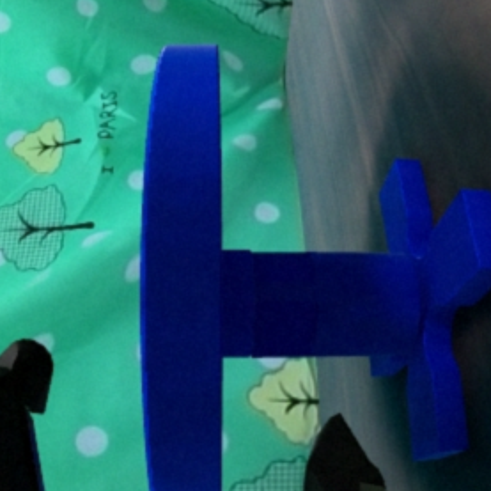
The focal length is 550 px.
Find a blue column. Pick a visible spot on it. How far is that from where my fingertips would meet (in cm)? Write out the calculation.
Where the fingertips would meet: at (183, 446), depth ≈ 12.3 cm
Blue column: at (357, 296), depth ≈ 20.1 cm
Ahead = object depth - fingertip depth = 20.1 - 12.3 = 7.8 cm
Right of the fingertips ≈ 6.0 cm
Down from the fingertips ≈ -3.5 cm
Total distance = √(ahead² + right² + down²) = √(7.8² + 6.0² + (-3.5)²) = 10.4 cm
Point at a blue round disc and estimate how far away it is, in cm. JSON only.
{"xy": [210, 300], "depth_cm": 12.1}
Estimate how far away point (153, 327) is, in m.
0.12
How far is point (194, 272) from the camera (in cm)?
12.1
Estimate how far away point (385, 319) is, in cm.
20.1
